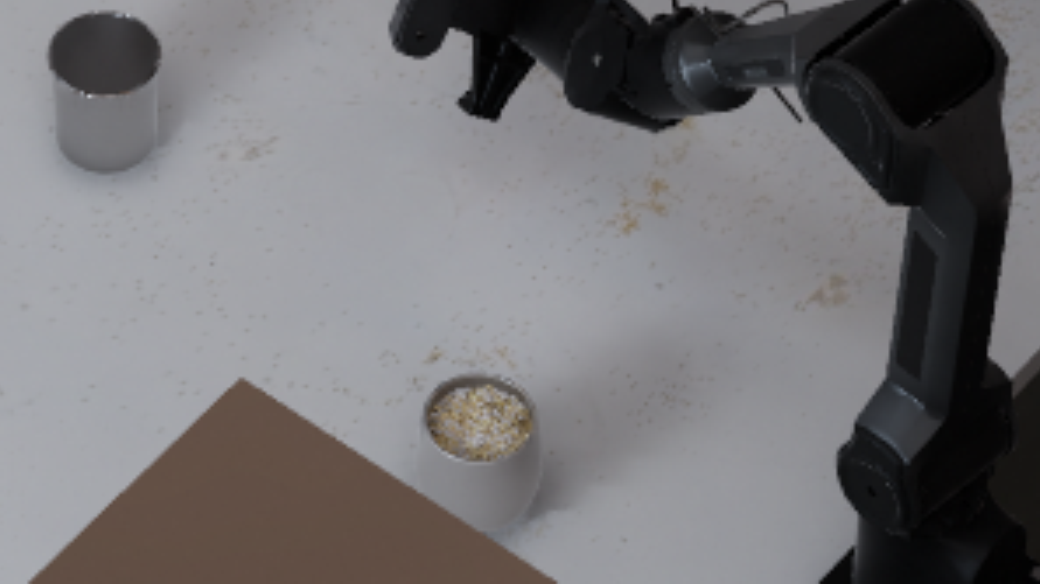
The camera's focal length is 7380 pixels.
(1) Need the metal beaker located at <117, 75>'s length.
Solution: Somewhere around 0.10 m.
(2) Camera-to-grains located at <488, 435> range?
Solution: Around 4.31 m.
(3) the metal beaker located at <117, 75>, width
Solution: Just about 0.06 m.
(4) Say how far the grains located at <488, 435> is from the light grey cup located at <505, 494>.
Solution: That's roughly 0.04 m.
